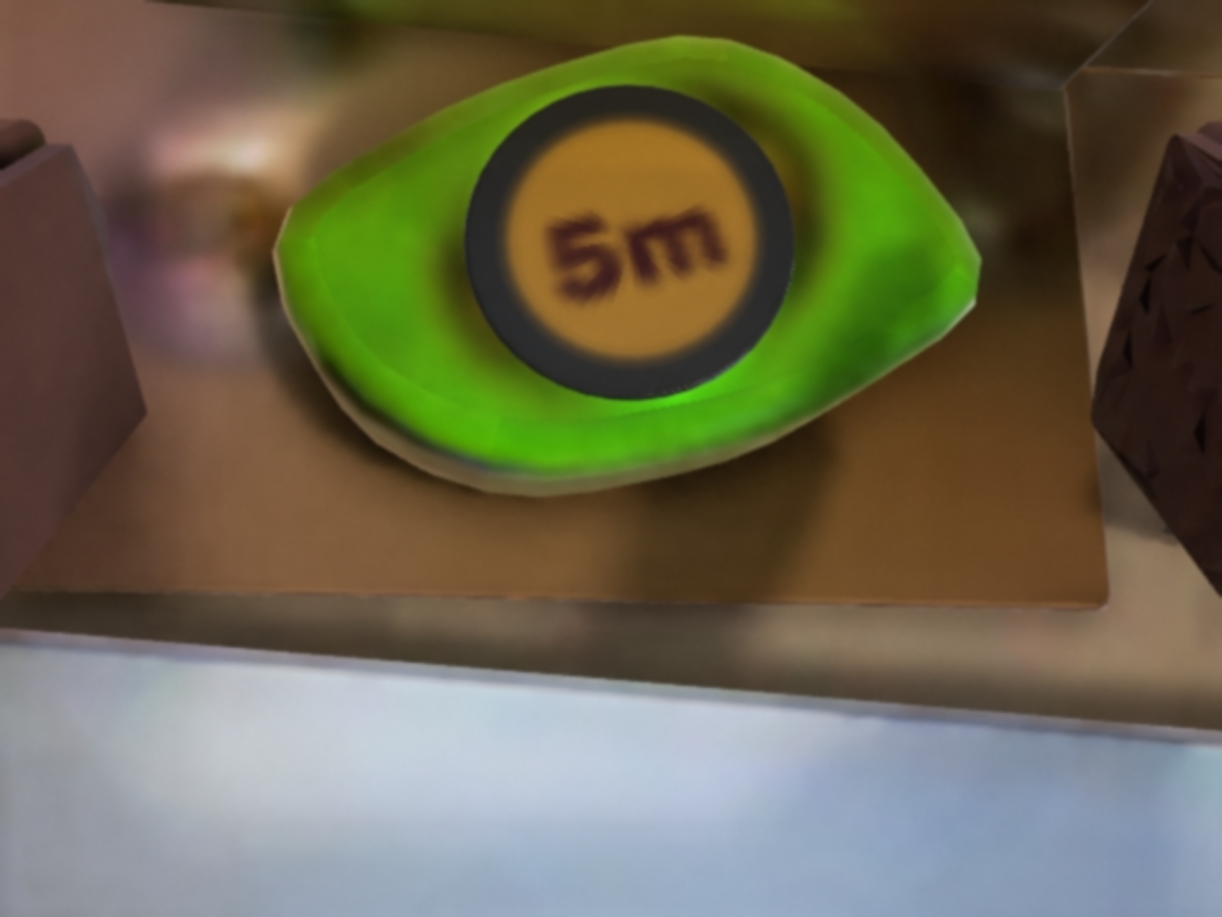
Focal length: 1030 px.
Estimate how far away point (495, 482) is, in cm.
11.7
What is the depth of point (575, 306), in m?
0.107
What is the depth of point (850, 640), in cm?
13.7
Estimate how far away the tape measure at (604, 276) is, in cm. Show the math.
Real span: about 6.7 cm
Edge pixels: (341, 408), (889, 134)
Span in the image = sqrt((889 - 341)^2 + (408 - 134)^2) = 613 px
Distance = focal length * real span / span in the image = 1030 * 6.7 / 613 = 11.3 cm
